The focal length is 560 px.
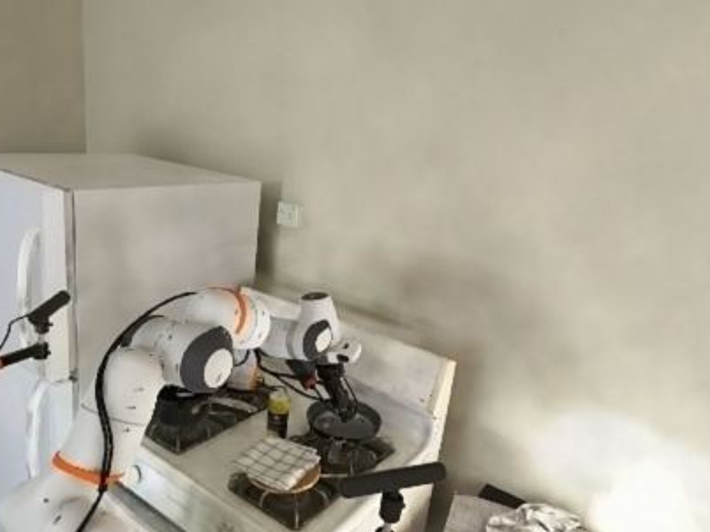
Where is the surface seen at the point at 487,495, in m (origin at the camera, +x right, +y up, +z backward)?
(0.385, -0.685, -1.660)

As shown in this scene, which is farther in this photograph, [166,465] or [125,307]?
[125,307]

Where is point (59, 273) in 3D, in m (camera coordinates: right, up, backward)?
(-0.736, -0.021, -1.328)

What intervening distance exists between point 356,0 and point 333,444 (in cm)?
128.5

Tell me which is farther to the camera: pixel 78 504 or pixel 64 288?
pixel 64 288

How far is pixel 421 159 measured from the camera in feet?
5.483

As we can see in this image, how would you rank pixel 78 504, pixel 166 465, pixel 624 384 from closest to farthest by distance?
pixel 78 504 → pixel 166 465 → pixel 624 384

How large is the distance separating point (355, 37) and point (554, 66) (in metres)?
0.604

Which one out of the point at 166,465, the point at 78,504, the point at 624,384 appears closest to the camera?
the point at 78,504

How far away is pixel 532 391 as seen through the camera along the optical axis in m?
1.605

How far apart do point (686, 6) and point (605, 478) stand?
117.1cm

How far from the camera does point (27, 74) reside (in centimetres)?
225.1

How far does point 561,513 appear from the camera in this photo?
5.099ft

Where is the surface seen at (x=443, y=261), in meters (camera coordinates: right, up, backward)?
(0.256, 0.010, -1.687)

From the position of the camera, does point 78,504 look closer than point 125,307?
Yes

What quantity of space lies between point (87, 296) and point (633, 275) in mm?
1388

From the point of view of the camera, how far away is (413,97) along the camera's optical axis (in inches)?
65.16

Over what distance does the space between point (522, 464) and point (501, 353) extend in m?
0.338

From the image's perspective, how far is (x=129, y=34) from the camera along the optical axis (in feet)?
7.437

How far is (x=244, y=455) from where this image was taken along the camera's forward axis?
130.8 centimetres

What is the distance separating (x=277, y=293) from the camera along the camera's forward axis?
206.2 centimetres

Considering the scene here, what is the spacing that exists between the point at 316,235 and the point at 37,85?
143.2cm

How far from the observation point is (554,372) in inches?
61.61
